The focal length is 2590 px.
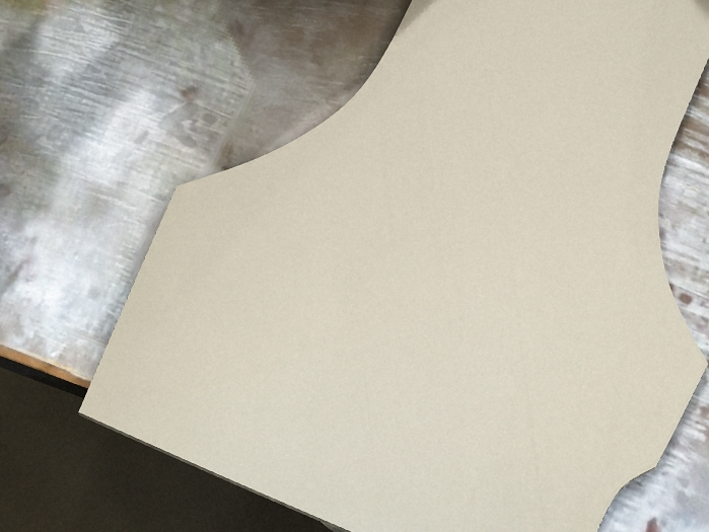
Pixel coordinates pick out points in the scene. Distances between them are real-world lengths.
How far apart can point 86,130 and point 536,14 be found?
0.45 meters

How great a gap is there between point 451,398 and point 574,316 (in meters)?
0.14

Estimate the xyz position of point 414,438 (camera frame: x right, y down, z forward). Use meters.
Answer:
(0.054, 0.156, 2.347)

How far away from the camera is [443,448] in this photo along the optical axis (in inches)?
92.29

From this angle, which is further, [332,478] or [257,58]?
[257,58]

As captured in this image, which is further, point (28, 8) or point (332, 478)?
point (28, 8)

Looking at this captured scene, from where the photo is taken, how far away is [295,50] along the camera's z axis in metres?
2.49

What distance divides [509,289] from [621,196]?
14.3 centimetres

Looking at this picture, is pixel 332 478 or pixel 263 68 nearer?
pixel 332 478

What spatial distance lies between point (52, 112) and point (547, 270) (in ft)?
1.61

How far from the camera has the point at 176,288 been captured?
7.839ft

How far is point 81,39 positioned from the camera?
2485 millimetres

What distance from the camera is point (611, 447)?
234.9 centimetres

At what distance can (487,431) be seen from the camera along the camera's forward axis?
235.1 centimetres

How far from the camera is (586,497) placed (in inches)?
91.84

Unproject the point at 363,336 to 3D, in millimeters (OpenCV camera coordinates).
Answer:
(8, 65, 2378)

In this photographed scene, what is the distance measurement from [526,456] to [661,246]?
0.25m

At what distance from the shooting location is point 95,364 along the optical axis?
2.37 meters

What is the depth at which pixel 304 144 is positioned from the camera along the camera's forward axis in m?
2.44

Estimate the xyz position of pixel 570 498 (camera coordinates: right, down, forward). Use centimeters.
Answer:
(19.4, 20.9, 233.2)

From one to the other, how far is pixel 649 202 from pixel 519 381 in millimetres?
218
